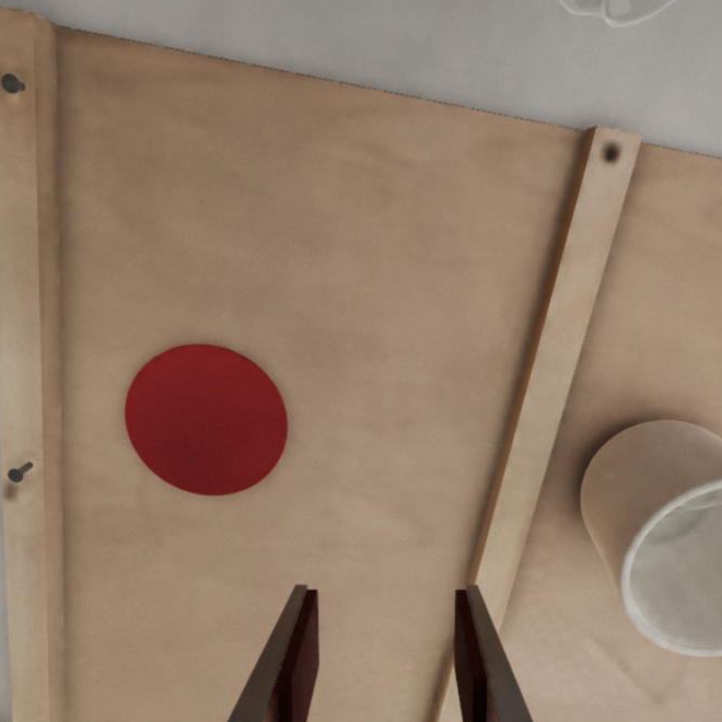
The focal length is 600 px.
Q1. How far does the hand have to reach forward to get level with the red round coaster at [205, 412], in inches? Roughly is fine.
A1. 6 inches

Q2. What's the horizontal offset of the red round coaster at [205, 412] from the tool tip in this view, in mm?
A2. Left by 102 millimeters

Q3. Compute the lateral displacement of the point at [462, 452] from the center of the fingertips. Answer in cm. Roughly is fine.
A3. Right by 4 centimeters

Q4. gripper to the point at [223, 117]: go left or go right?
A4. Left

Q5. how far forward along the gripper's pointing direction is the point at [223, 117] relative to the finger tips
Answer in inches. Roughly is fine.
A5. 5 inches

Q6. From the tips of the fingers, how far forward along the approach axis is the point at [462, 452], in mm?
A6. 169 millimeters

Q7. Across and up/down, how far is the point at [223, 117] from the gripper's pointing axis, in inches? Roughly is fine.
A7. Left by 3 inches / up by 7 inches

